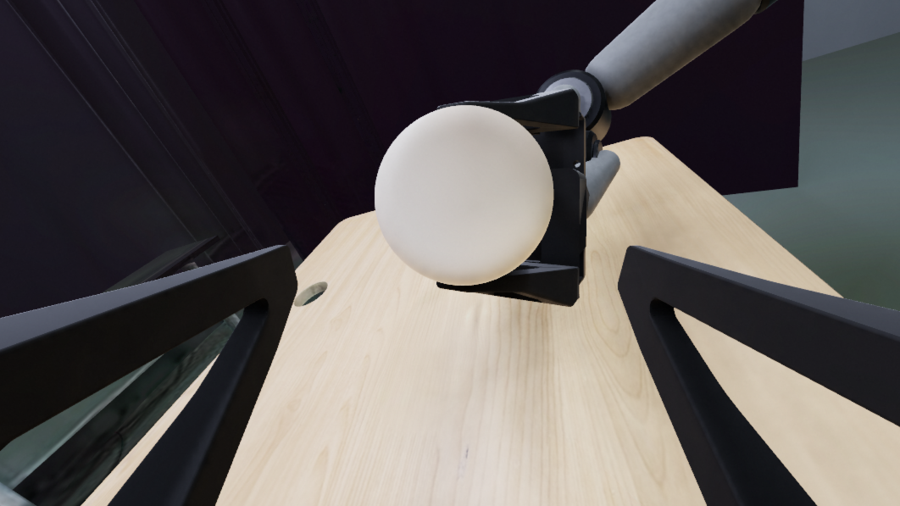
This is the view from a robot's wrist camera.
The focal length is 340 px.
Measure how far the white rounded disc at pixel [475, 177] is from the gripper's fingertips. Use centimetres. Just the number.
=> 3.5
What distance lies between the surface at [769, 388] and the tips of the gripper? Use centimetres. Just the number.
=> 21.8
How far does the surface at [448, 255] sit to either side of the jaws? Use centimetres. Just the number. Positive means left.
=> +0.3
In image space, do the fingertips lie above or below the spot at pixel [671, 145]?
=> below
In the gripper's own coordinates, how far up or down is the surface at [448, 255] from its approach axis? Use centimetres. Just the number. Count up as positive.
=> -1.1
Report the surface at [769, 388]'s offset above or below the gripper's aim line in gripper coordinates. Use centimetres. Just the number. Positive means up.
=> -11.9
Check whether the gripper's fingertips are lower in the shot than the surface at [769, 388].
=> no
